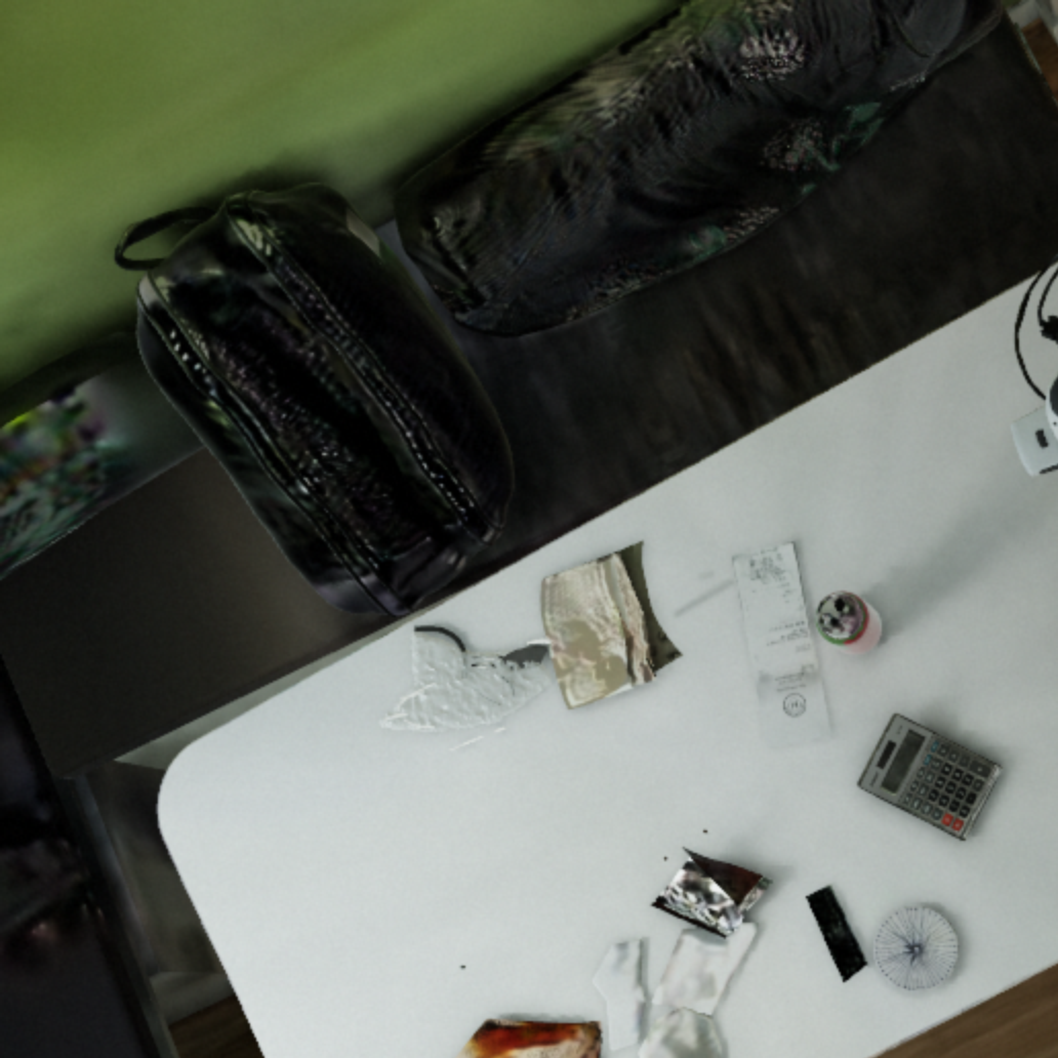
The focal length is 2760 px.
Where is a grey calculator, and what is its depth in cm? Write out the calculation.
Position in the image: (952, 792)
Opposite edges: (874, 748), (983, 804)
Size in pixels = sqrt((983 - 874)^2 + (804 - 748)^2) = 123 px
Physical size ≈ 14.8 cm
Depth = focal length * physical size / size in pixels = 2760 * 14.8 / 123 = 332.1 cm
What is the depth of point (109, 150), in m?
3.299
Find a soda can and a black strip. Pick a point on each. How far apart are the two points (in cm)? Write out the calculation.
Soda can: at (835, 622), depth ≈ 327.7 cm
Black strip: at (837, 919), depth ≈ 335.4 cm
Offset across the image ≈ 36.1 cm
Depth offset = 335.4 - 327.7 = 7.7 cm
Distance = sqrt(offset across the image^2 + depth offset^2) = sqrt(36.1^2 + 7.7^2) = 36.9 cm
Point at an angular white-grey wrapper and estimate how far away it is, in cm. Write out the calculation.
Position in the image: (620, 989)
Opposite edges: (615, 943), (623, 1047)
Size in pixels = sqrt((623 - 615)^2 + (1047 - 943)^2) = 104 px
Physical size ≈ 12.8 cm
Depth = focal length * physical size / size in pixels = 2760 * 12.8 / 104 = 339.7 cm
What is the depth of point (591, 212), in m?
3.635
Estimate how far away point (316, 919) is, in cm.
351.6
